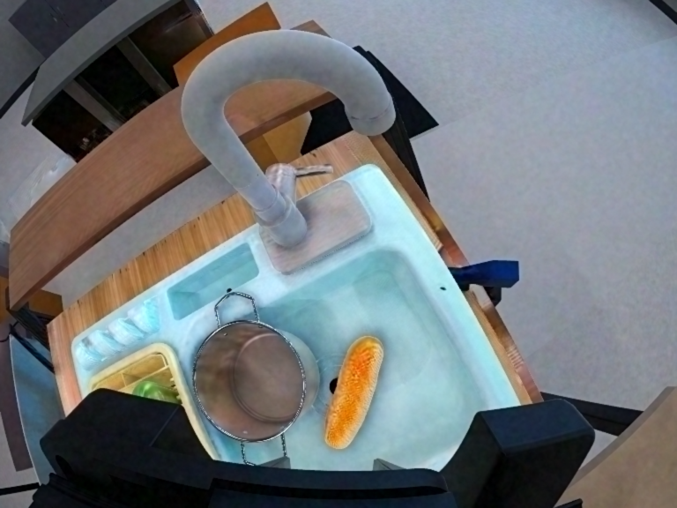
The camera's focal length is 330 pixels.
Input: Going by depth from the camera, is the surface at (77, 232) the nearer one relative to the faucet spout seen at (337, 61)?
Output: no
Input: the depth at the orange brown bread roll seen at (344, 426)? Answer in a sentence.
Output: The orange brown bread roll seen at (344, 426) appears at a camera distance of 248 mm.
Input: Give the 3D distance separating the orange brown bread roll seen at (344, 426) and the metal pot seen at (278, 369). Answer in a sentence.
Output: The distance of the orange brown bread roll seen at (344, 426) from the metal pot seen at (278, 369) is about 83 mm.
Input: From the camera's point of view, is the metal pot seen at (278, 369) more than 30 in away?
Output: no
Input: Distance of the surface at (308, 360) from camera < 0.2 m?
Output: no
